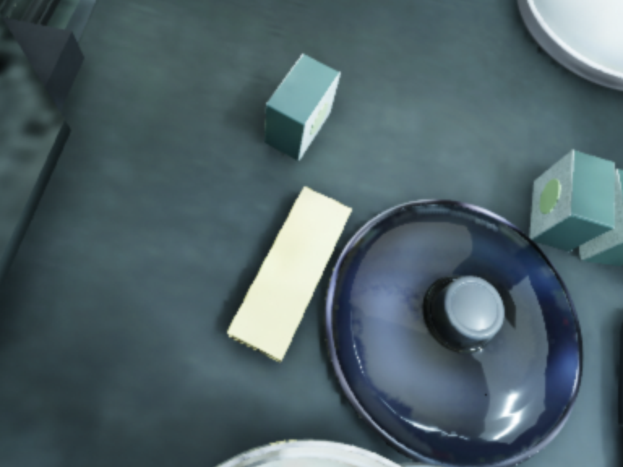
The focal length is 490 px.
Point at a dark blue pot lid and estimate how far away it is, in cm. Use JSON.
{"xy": [448, 328], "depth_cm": 20.6}
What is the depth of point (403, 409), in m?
0.20
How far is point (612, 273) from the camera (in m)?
0.25
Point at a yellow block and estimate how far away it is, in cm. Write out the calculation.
Location: (284, 268)
Edge pixels: (253, 348), (328, 197)
Span in pixels = √((328 - 253)² + (348 - 197)²) = 169 px
True span ≈ 7.6 cm
Distance from the camera = focal length × true span / span in pixels = 490 × 7.6 / 169 = 22.0 cm
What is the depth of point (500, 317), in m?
0.20
